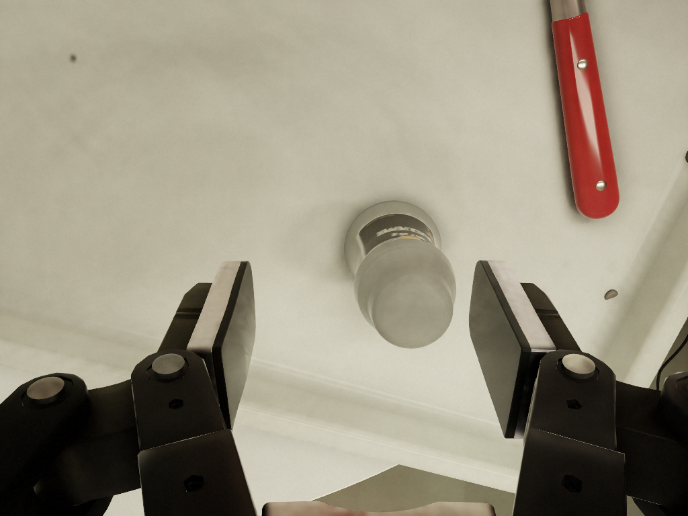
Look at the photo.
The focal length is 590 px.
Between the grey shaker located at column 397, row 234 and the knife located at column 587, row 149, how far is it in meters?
Just about 0.088 m.
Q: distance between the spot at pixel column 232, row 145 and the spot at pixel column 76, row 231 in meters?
The distance is about 0.081 m.
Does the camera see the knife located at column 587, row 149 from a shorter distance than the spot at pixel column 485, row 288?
No
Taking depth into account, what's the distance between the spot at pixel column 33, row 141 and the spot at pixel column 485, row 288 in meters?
Somewhere around 0.206 m.
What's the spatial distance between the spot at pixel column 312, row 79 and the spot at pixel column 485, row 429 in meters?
About 0.192 m.
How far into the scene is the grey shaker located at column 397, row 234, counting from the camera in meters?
I'd estimate 0.229 m.
